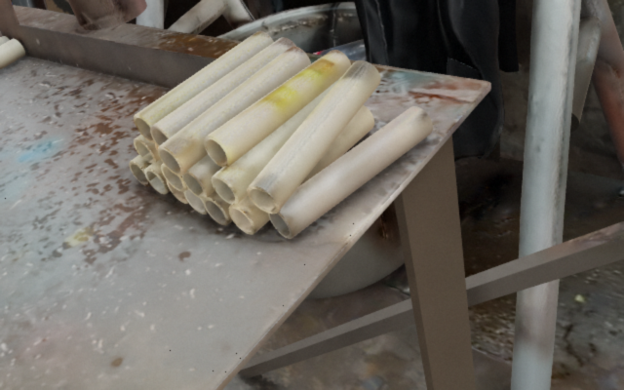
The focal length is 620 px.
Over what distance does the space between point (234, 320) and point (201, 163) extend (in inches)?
4.16

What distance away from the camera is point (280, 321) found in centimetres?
33.5

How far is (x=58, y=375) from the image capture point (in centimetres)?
33.7

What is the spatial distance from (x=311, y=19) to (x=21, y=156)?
3.509ft

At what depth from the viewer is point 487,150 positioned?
3.509 feet

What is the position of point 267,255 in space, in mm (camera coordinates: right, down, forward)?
(-27, 37, 375)

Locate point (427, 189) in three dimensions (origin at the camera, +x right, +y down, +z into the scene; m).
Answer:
(0.089, -0.004, 0.478)

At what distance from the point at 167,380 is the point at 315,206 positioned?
13.0cm

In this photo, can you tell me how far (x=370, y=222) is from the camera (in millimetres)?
380

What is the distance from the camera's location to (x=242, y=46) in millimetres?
462

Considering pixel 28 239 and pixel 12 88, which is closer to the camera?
pixel 28 239

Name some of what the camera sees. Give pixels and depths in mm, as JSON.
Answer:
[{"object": "long metal bar", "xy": [565, 257], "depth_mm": 619}]

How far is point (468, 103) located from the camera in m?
0.45

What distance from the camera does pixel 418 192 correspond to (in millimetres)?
468

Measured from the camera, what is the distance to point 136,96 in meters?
0.59

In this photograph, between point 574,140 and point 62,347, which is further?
point 574,140

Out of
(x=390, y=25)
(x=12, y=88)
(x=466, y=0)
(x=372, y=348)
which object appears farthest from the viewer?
(x=372, y=348)

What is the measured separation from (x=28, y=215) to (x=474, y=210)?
1180 millimetres
